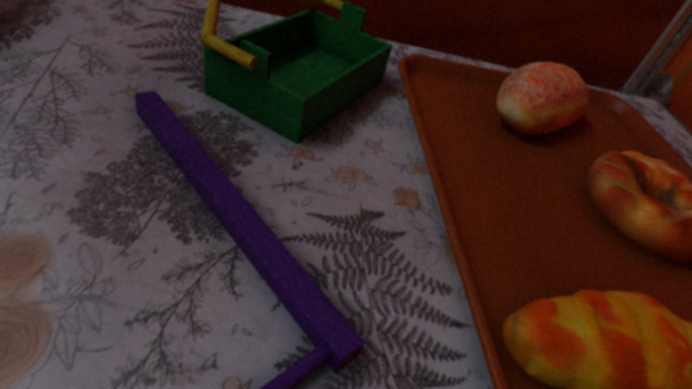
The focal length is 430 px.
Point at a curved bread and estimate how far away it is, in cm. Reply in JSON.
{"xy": [633, 199], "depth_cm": 30.2}
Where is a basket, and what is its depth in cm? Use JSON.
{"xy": [289, 65], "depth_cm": 37.0}
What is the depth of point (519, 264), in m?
0.27
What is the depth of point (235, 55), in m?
0.28
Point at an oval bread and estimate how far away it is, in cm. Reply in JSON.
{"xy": [527, 104], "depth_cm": 35.3}
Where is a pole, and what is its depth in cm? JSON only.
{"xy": [223, 201], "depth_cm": 23.1}
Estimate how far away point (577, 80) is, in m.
0.38
